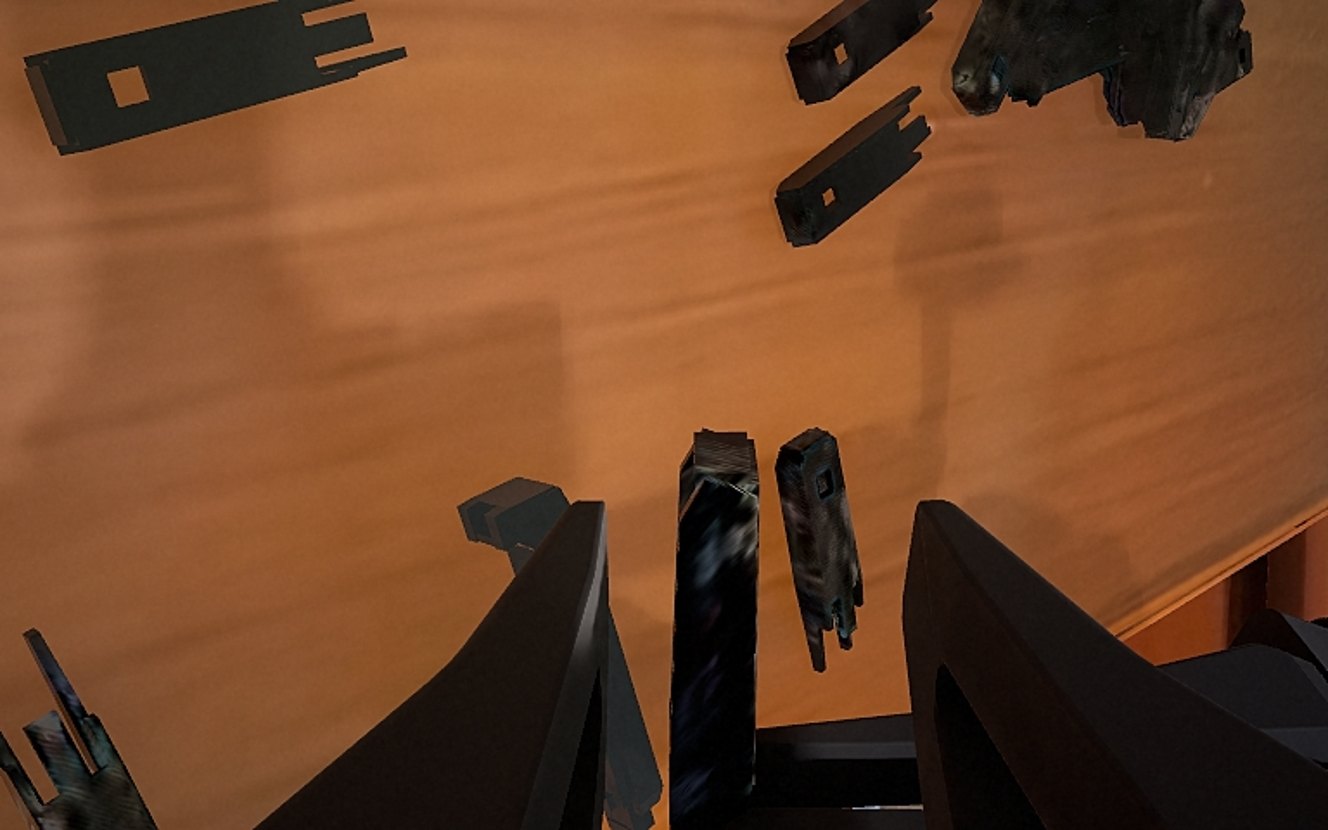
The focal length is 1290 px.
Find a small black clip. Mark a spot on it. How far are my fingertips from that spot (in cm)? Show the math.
Where the fingertips would meet: pixel (758, 554), depth: about 11.8 cm
Small black clip: pixel (806, 223), depth: about 26.8 cm
Forward = object depth - fingertip depth = 26.8 - 11.8 = 15.0 cm
Right of the fingertips: about 2.1 cm
Down from the fingertips: about -5.2 cm
Straight-line distance = sqrt(forward^2 + right^2 + down^2) = sqrt(15.0^2 + 2.1^2 + (-5.2)^2) = 16.0 cm
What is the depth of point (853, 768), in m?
0.154
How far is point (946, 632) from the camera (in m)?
0.102
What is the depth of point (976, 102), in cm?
30.5
